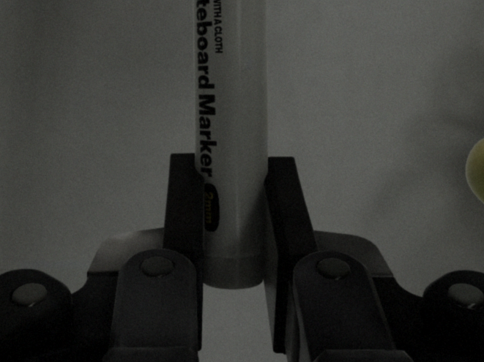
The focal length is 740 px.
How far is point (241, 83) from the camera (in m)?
0.14
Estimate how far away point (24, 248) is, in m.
0.33
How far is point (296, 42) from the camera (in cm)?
29.5
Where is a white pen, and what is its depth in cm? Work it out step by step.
Location: (219, 142)
Opposite edges: (193, 44), (267, 44)
Size in the image = 267 - 193 = 74 px
True size ≈ 1.4 cm
Depth = focal length · true size / size in the image = 740 · 1.4 / 74 = 14.0 cm
